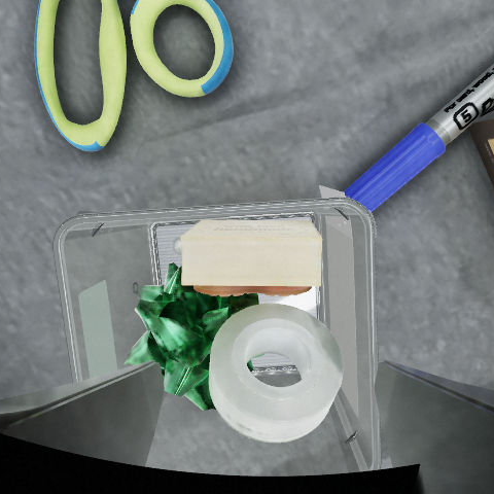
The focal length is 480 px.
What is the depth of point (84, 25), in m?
0.212
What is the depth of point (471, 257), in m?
0.230
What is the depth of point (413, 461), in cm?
10.2
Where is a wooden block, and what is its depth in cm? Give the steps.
Location: (263, 251)
Endpoints: (182, 258), (321, 258)
Apparent size = 321 − 182 = 139 px
True size ≈ 5.1 cm
Distance = focal length × true size ÷ apparent size = 480 × 5.1 ÷ 139 = 17.6 cm
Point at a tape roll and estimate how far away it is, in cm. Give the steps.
Location: (275, 323)
Endpoints: (276, 303), (276, 442)
Apparent size = 442 − 303 = 139 px
True size ≈ 5.5 cm
Distance = focal length × true size ÷ apparent size = 480 × 5.5 ÷ 139 = 19.0 cm
